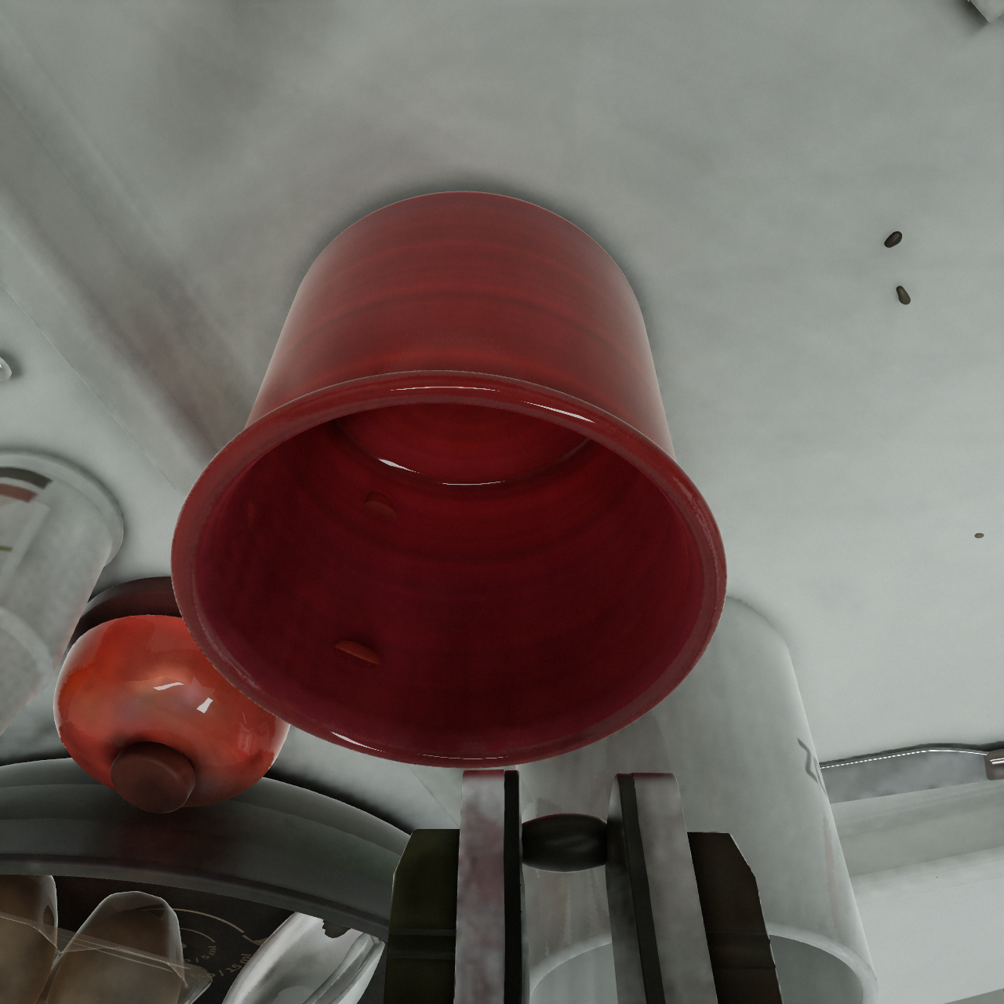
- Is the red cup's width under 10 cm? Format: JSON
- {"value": true}
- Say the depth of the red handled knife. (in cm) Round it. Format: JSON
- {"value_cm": 33}
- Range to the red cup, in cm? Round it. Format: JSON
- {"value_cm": 15}
